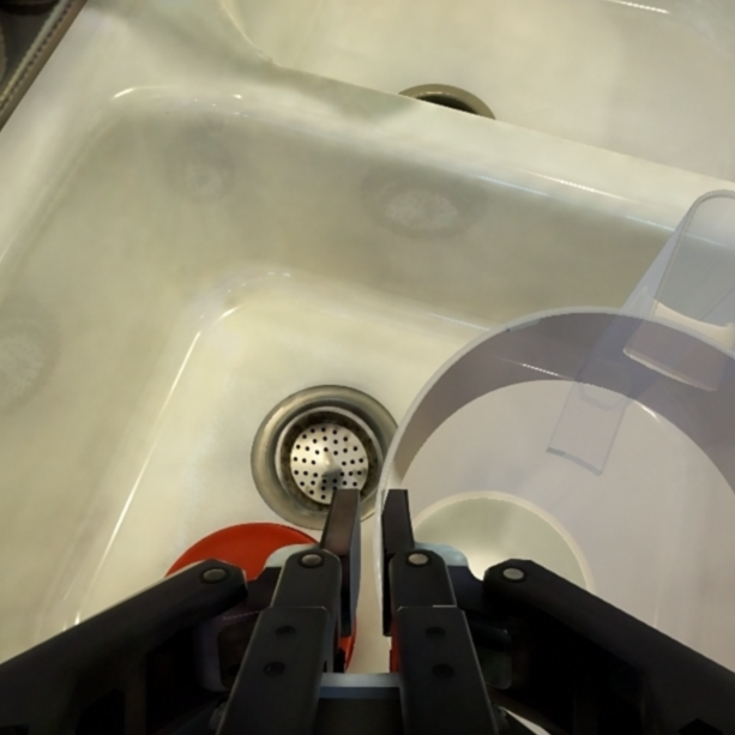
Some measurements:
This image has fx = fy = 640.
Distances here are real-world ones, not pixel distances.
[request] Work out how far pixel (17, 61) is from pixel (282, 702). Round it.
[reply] About 14 in.
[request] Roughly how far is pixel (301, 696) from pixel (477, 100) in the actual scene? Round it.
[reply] About 24 in.
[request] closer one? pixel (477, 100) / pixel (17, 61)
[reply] Pixel (17, 61).
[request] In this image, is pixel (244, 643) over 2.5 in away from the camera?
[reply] Yep.
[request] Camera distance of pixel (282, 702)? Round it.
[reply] About 3 in.
